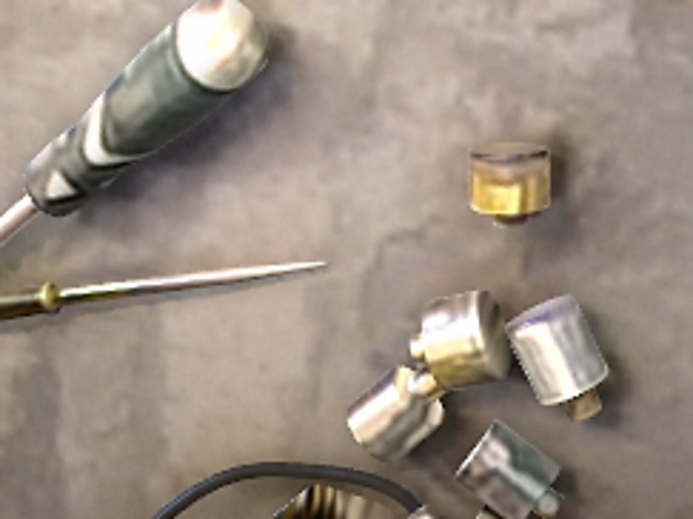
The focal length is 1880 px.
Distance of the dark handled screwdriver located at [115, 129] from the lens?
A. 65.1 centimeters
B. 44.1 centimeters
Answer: A. 65.1 centimeters
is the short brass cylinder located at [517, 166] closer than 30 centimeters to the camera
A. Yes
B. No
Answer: B. No
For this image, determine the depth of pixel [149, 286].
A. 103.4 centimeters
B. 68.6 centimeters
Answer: B. 68.6 centimeters
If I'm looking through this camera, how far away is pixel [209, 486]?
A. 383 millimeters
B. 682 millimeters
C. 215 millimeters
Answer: B. 682 millimeters
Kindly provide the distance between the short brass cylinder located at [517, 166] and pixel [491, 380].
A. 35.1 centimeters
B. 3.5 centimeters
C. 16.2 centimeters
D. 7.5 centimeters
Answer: D. 7.5 centimeters
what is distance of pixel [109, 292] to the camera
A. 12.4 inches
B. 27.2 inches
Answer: B. 27.2 inches
